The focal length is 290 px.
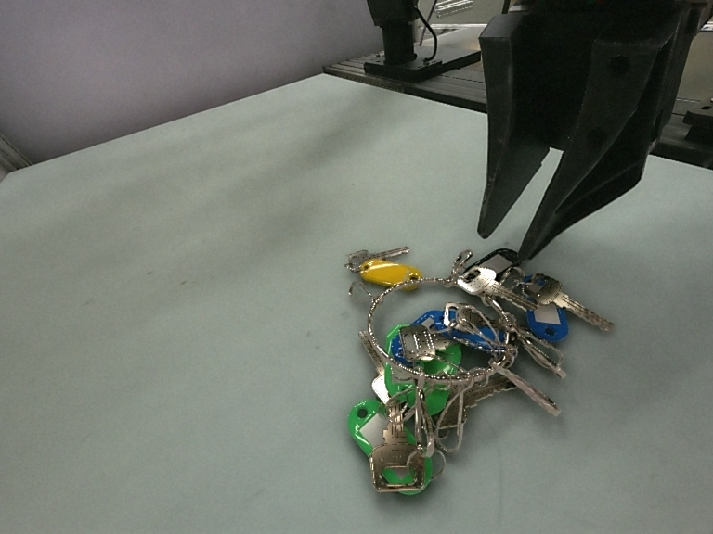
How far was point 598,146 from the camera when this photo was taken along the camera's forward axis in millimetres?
127

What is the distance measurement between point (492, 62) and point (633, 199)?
183mm

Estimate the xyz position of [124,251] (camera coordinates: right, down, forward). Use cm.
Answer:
(-23.8, -1.6, 32.5)

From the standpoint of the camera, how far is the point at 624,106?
0.110 m

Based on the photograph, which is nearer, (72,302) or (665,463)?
(665,463)

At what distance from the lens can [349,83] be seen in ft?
2.165

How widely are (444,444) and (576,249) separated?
166mm

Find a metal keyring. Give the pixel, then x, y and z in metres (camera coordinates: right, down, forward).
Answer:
[444, 379], at (0.042, 0.053, 0.134)

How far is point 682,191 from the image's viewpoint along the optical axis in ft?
0.708

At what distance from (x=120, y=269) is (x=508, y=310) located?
34.8 cm

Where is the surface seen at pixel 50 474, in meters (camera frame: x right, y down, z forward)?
(-0.163, 0.112, 0.172)

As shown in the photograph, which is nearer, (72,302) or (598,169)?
(598,169)

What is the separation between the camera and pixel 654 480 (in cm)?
10.9

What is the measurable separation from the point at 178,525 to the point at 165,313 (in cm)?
14.8

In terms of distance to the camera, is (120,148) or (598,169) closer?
(598,169)

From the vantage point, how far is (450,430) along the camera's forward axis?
0.456 ft

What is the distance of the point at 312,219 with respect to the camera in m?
0.297

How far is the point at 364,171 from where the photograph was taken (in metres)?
0.349
